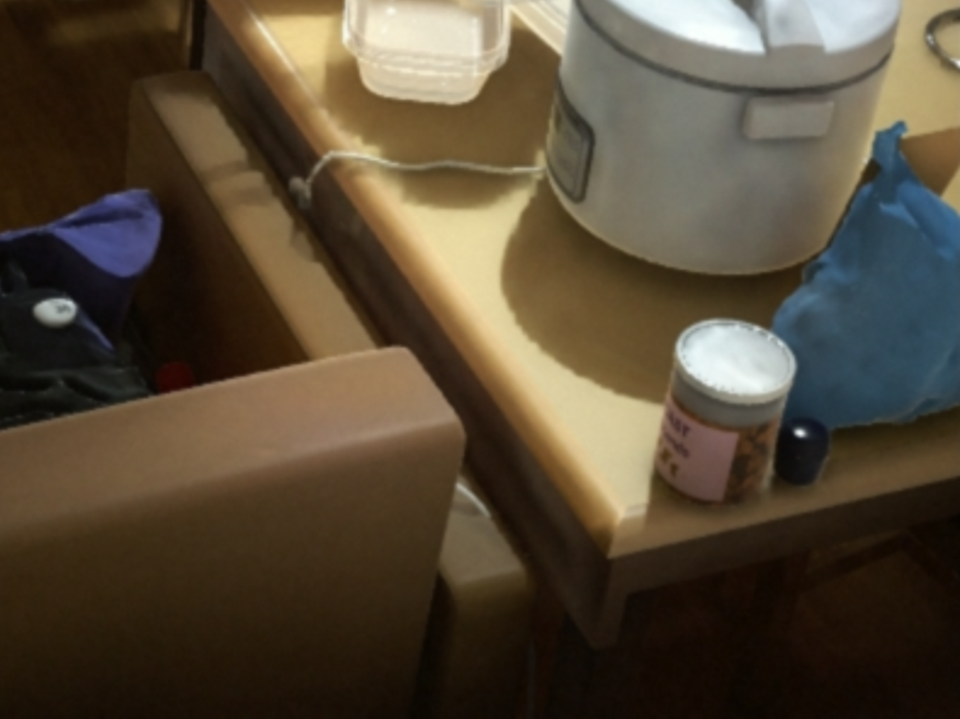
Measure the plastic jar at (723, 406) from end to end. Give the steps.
True size ≈ 13.9 cm
Opposite edges: (699, 504), (744, 323)
Apparent size = sqrt((744 - 699)^2 + (504 - 323)^2) = 187 px
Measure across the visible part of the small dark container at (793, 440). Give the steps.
True size ≈ 5.3 cm
Opposite edges: (789, 484), (812, 417)
Apparent size = sqrt((812 - 789)^2 + (484 - 417)^2) = 71 px
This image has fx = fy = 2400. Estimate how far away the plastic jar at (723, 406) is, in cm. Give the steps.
Distance from the camera = focal length * true size / apparent size = 2400 * 13.9 / 187 = 178.4 cm
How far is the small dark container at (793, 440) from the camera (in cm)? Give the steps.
Distance from the camera = focal length * true size / apparent size = 2400 * 5.3 / 71 = 179.2 cm
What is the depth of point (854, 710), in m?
2.723
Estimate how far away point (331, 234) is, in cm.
221.4
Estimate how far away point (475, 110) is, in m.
2.197
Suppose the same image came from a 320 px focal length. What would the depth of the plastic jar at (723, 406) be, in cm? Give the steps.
Distance from the camera = focal length * true size / apparent size = 320 * 13.9 / 187 = 23.8 cm
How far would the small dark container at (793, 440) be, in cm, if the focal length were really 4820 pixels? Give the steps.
Distance from the camera = focal length * true size / apparent size = 4820 * 5.3 / 71 = 359.8 cm
